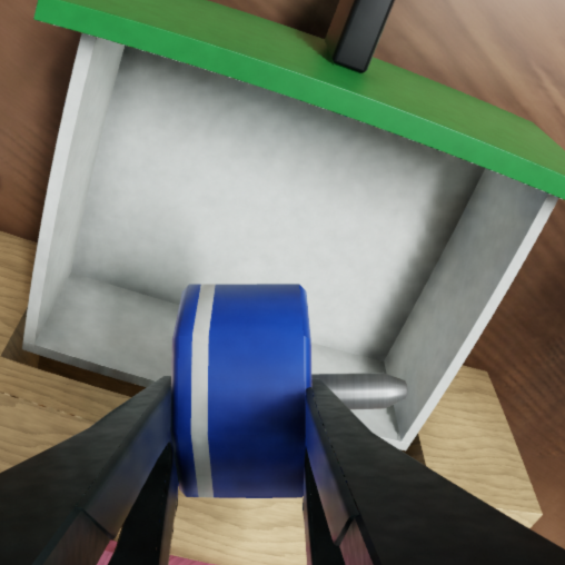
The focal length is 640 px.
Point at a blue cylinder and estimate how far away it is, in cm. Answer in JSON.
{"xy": [250, 407], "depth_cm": 11.2}
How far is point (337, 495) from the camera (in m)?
0.070
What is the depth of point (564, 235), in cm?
23.2
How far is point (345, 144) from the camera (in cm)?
20.2
